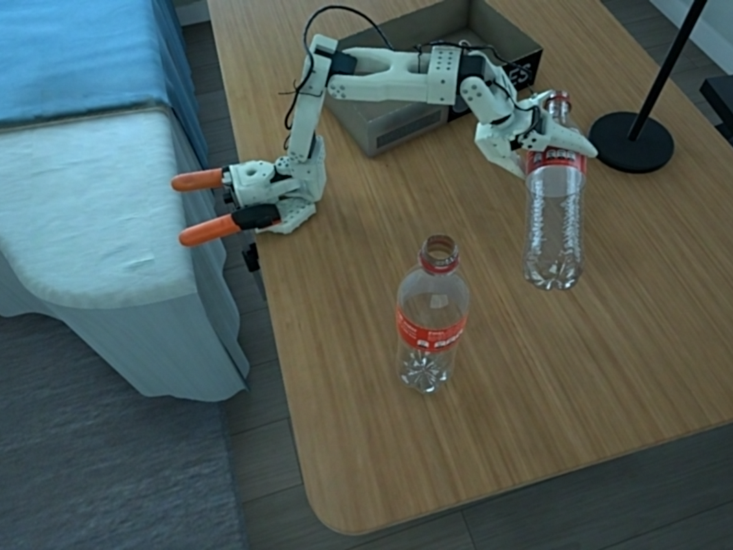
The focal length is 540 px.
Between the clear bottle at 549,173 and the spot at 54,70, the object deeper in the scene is the spot at 54,70.
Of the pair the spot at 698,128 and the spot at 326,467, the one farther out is the spot at 698,128.
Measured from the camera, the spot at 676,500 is 122.4 centimetres away.
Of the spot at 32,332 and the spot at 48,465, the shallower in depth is the spot at 48,465.
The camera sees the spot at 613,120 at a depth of 81.4 centimetres.
